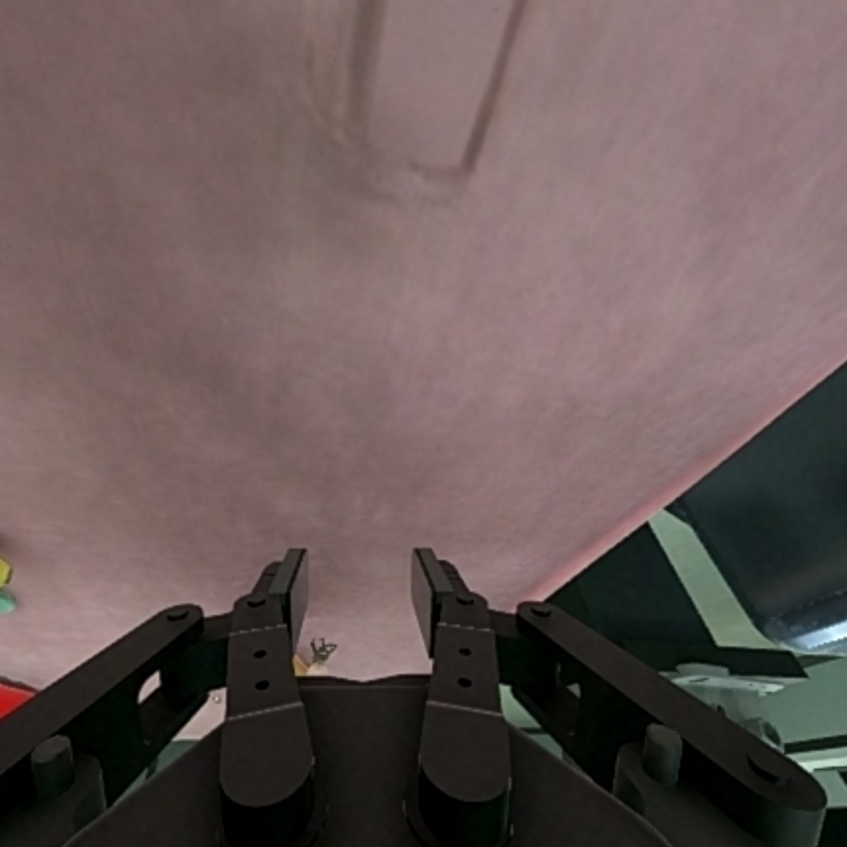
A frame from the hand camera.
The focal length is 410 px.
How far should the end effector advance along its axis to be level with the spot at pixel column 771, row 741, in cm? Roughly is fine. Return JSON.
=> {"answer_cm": 15}
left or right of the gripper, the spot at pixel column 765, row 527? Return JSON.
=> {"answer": "right"}
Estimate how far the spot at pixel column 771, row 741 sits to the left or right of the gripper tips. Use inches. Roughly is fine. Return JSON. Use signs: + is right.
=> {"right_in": 14}
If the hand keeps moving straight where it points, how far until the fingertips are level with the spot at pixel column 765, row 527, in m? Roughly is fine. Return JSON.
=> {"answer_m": 0.16}
